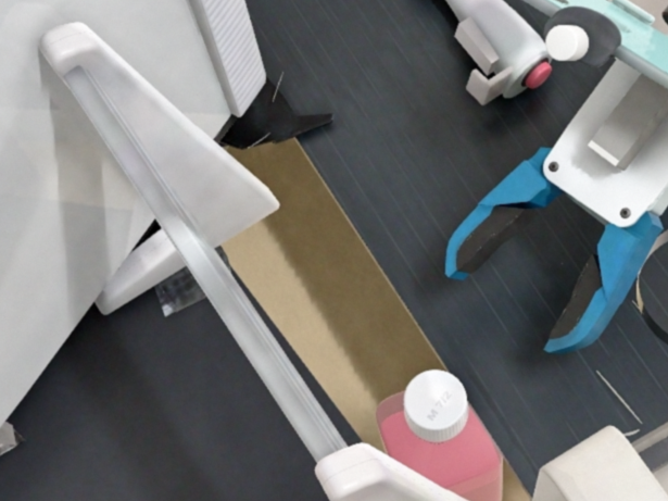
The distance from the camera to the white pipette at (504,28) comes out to 96.8 cm.
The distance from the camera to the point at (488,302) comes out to 92.1 cm.
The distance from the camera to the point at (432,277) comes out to 93.2 cm.
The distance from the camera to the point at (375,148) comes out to 97.8 cm.
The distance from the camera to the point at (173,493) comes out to 88.8 cm.
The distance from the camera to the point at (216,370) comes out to 91.9 cm.
